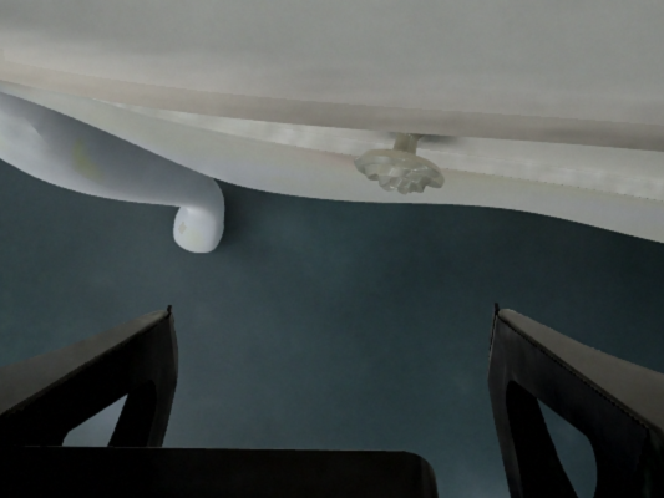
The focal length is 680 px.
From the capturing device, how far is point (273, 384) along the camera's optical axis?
2.917 ft

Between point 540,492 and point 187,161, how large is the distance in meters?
0.32

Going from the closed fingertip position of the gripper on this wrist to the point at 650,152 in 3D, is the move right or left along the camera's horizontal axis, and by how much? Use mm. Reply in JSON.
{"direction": "right", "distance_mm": 99}

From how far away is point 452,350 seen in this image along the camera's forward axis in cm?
86.9

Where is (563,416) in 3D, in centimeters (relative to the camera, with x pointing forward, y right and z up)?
(10.3, 3.5, -2.5)

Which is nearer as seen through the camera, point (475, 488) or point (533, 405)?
point (533, 405)

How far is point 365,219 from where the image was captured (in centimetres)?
90.0

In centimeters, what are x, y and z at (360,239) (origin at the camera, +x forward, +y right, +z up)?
(89.8, 3.8, 1.2)

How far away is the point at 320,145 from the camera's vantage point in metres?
0.28

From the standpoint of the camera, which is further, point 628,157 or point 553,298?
point 553,298

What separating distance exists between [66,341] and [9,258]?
144 mm

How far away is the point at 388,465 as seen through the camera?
0.227ft

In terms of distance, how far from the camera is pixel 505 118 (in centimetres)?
13.7

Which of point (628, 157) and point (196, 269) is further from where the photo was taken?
point (196, 269)

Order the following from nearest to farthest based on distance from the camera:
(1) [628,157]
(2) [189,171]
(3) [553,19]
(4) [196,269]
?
(3) [553,19] → (1) [628,157] → (2) [189,171] → (4) [196,269]

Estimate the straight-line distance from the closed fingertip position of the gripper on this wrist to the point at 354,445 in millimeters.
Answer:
755

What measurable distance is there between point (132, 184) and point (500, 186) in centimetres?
35.7

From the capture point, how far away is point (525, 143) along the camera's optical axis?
226 mm

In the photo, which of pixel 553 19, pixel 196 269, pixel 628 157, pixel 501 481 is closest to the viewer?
pixel 553 19

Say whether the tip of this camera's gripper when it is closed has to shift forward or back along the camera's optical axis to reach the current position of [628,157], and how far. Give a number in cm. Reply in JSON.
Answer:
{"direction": "forward", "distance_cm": 7.0}

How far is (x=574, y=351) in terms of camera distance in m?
0.11

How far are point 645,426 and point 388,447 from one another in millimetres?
819

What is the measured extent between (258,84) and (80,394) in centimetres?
7.1

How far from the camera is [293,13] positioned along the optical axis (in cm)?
13.9

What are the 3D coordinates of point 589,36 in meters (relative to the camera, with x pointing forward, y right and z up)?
(0.132, 0.050, 0.041)

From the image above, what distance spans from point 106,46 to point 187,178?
0.53m

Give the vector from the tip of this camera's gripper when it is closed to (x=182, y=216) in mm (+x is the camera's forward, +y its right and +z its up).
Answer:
(701, -186, 60)
